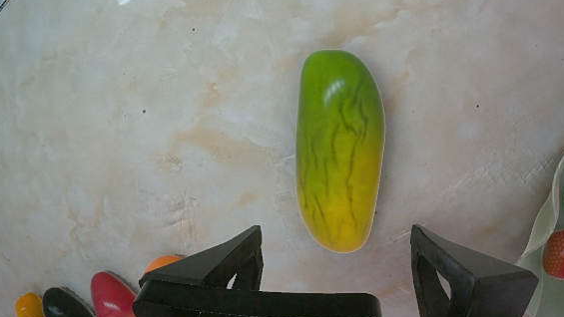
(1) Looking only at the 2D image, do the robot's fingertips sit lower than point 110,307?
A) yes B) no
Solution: B)
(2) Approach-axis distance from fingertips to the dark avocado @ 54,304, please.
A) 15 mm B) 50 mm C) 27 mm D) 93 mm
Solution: C)
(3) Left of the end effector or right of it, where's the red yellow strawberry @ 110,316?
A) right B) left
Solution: B)
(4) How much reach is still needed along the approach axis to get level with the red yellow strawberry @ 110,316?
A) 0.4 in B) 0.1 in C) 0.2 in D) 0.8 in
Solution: D)
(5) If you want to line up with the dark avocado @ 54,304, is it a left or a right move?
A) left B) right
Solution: A)
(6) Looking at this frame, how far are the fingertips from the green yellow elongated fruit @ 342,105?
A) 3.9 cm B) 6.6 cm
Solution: B)
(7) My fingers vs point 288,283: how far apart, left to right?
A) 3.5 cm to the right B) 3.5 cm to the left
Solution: B)
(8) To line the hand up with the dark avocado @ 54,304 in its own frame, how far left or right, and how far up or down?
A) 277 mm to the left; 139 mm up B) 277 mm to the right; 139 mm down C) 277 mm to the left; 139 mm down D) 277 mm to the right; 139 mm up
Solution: C)
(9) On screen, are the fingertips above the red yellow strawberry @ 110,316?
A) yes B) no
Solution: A)
